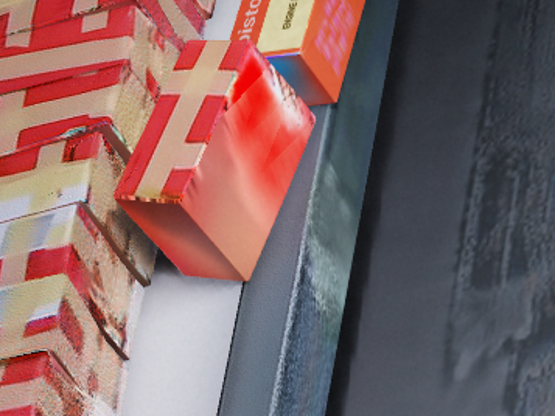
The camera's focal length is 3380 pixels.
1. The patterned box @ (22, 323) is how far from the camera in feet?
~6.9 feet
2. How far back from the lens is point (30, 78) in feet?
~7.4 feet
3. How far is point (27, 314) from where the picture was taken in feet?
~6.9 feet
